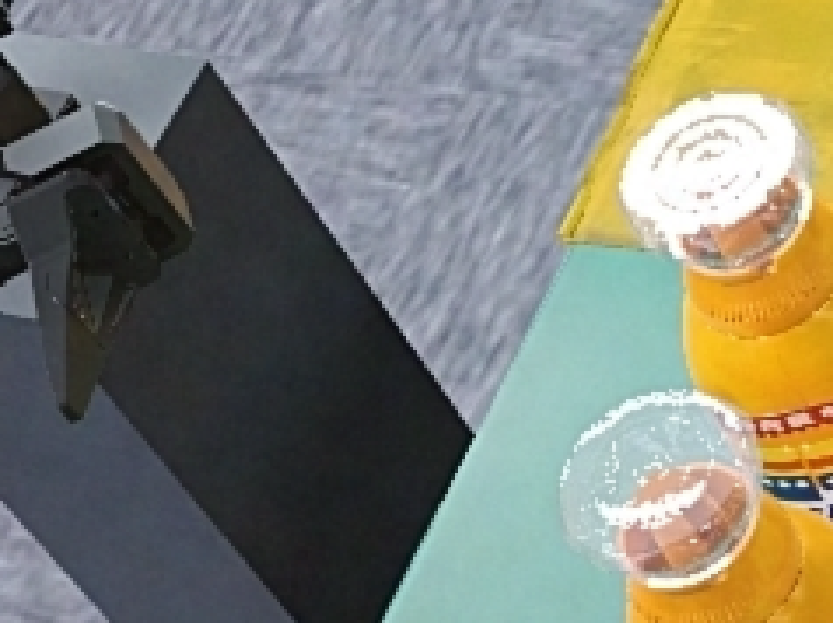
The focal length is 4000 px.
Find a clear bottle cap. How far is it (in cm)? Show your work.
Pixel: (708, 159)
Endpoints: (626, 158), (808, 203)
Size in pixels = √((808 − 626)² + (203 − 158)²) = 187 px
Physical size ≈ 6.4 cm
Depth = focal length × physical size ÷ size in pixels = 4000 × 6.4 ÷ 187 = 136.9 cm
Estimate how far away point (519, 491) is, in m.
1.637
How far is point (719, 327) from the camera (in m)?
1.315
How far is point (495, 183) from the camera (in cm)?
282.0
